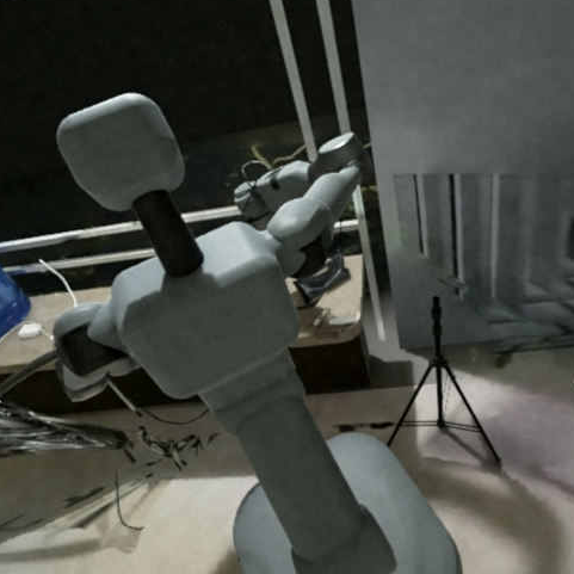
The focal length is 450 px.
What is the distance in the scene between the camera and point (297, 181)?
118.3 cm

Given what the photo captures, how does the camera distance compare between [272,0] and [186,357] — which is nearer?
[186,357]

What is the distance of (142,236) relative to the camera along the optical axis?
10.845 ft

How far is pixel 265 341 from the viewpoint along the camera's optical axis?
845 mm

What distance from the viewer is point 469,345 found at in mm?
1904

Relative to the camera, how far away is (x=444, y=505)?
1470 mm

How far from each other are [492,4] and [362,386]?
1.40 meters

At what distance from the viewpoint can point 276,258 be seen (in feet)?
2.69

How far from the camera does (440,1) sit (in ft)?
3.53

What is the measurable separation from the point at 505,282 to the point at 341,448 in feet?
2.91

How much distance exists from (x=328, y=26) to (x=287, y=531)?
1233mm

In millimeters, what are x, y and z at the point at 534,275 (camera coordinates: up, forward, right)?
(44, 1621, 937)

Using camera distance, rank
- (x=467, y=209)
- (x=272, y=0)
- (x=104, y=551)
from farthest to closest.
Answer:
(x=104, y=551), (x=467, y=209), (x=272, y=0)

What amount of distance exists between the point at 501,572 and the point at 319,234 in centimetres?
123.0

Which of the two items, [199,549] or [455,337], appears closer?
[199,549]

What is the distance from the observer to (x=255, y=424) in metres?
0.95

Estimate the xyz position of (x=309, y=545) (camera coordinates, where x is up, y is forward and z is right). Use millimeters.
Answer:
(-541, 905, 49)
